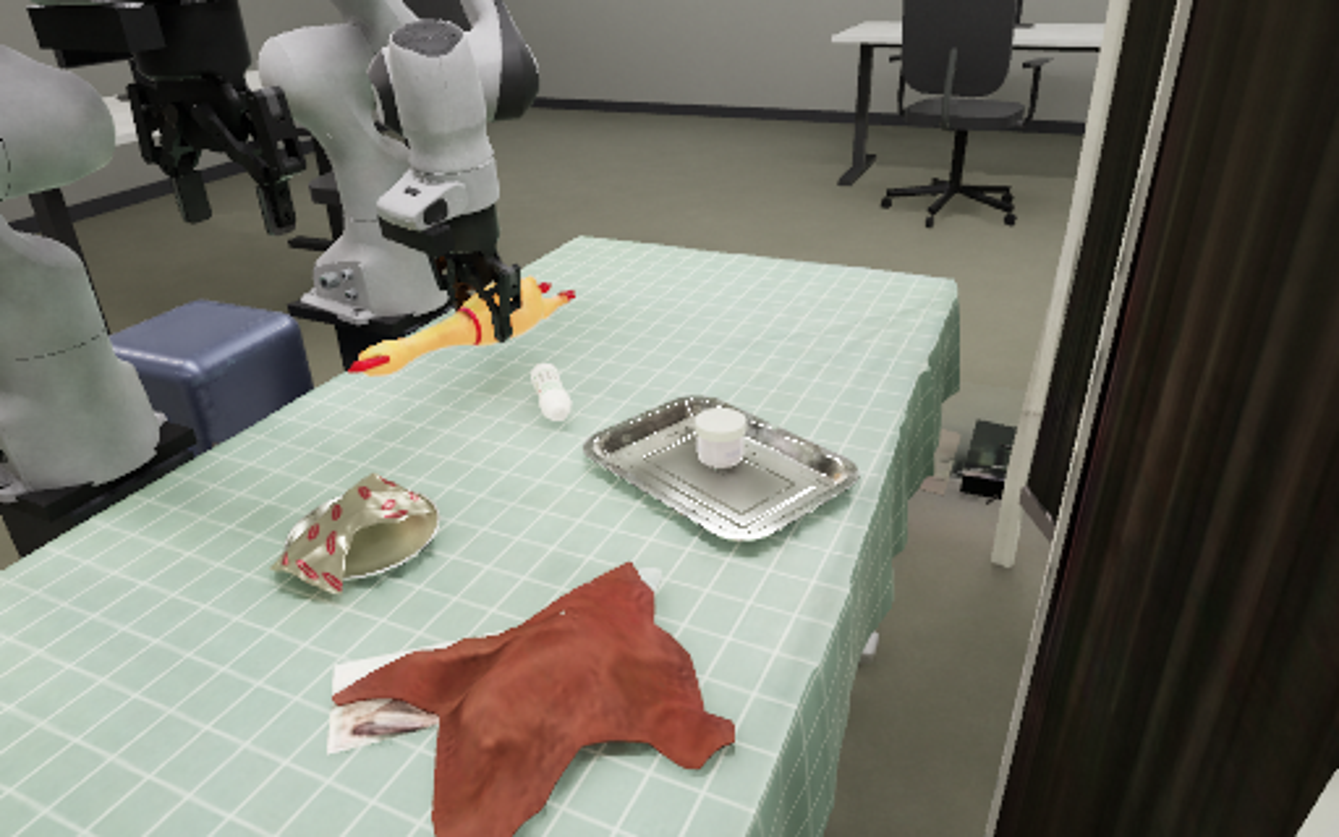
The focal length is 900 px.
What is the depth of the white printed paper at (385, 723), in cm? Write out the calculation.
Real size ≈ 7.7 cm
Edge pixels: (330, 727), (439, 721)
Size in pixels = √((439 - 330)² + (727 - 721)²) = 109 px
Distance from the camera = focal length × real size / size in pixels = 900 × 7.7 / 109 = 63.6 cm
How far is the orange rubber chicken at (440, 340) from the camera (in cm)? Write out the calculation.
Real size ≈ 15.9 cm
Edge pixels: (370, 376), (491, 316)
Size in pixels = √((491 - 370)² + (376 - 316)²) = 135 px
Distance from the camera = focal length × real size / size in pixels = 900 × 15.9 / 135 = 106.0 cm
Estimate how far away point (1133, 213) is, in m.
0.711
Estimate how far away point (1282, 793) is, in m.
0.681
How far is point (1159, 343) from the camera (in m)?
0.715
